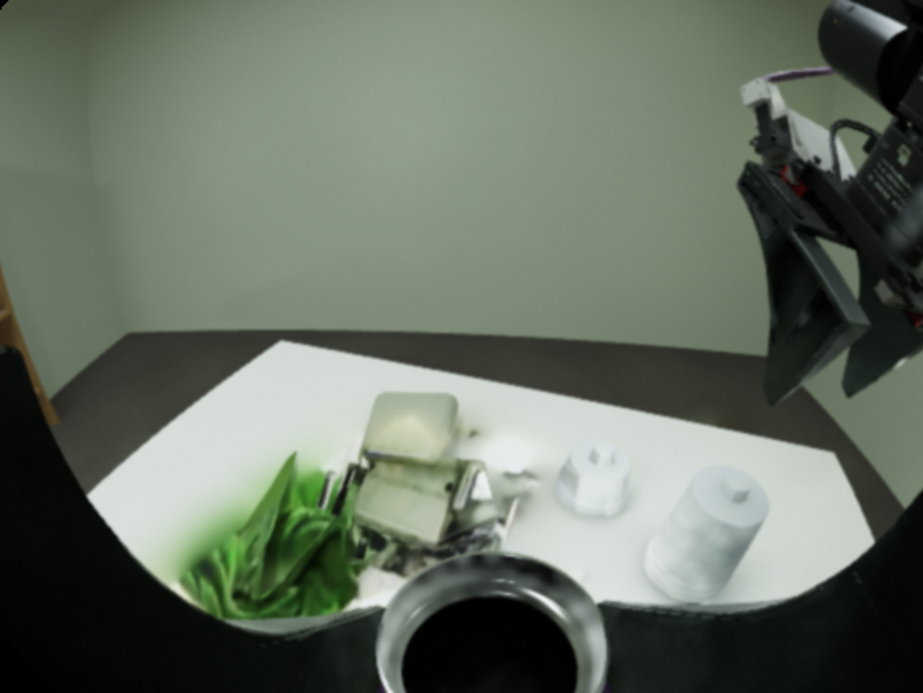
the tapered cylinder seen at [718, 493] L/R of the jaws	right
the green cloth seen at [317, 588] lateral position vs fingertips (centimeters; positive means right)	-17.9
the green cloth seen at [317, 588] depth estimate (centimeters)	41.5
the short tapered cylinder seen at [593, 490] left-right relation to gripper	right
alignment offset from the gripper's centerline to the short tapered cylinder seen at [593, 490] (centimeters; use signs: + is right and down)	(15.5, 18.8)
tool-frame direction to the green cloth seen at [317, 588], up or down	down
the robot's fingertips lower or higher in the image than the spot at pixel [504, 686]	higher
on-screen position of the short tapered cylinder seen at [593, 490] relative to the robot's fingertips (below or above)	above
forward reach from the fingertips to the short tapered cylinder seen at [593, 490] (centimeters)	37.1
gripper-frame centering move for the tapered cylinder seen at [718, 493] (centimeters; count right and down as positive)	(26.1, 13.1)
